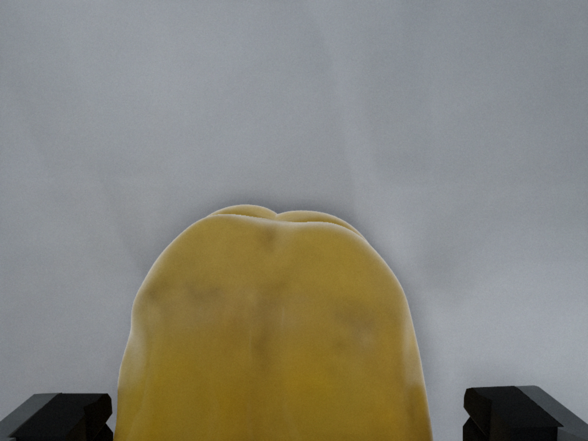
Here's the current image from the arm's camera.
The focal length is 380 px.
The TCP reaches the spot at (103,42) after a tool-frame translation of 1.9 in left, 3.5 in up and 0.9 in forward.
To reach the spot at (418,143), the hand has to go right.
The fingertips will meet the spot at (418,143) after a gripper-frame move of 1.5 in right, 2.5 in up and 1.1 in forward.
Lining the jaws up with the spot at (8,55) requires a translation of 2.9 in left and 3.4 in up.
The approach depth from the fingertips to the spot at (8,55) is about 1.0 in.
